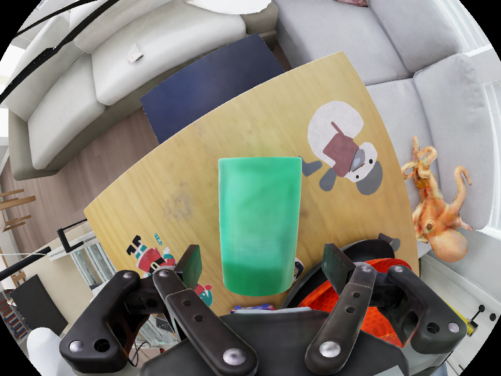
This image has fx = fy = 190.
| camera range to the green box seen at column 271, row 205 (centimetres) | 15.8 |
| distance, fingertips to the surface at column 361, row 222 (centimetres) | 18.9 |
| the surface at column 101, row 233 left-right relation to gripper | left |
